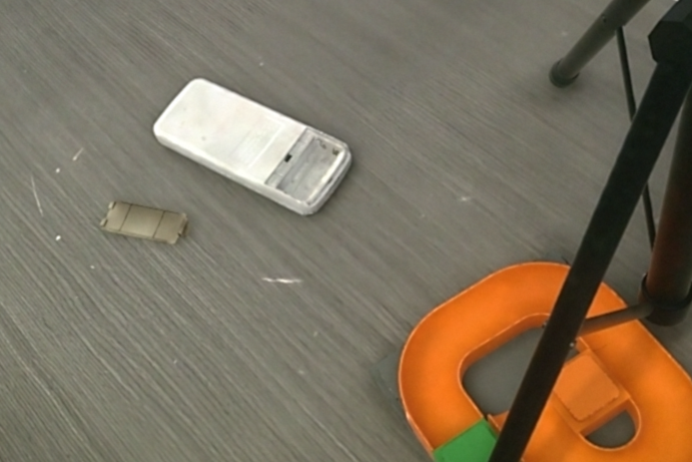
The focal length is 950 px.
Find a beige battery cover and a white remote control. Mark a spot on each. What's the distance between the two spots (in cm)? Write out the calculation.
Beige battery cover: at (156, 224), depth ≈ 61.7 cm
White remote control: at (275, 156), depth ≈ 60.9 cm
Gap in the image plane ≈ 9.0 cm
Depth gap = 61.7 − 60.9 = 0.8 cm
Total distance = √(gap in the image plane² + depth gap²) = √(9.0² + 0.8²) = 9.0 cm
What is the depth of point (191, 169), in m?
0.639
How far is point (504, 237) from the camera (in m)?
0.565
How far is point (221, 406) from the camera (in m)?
0.541
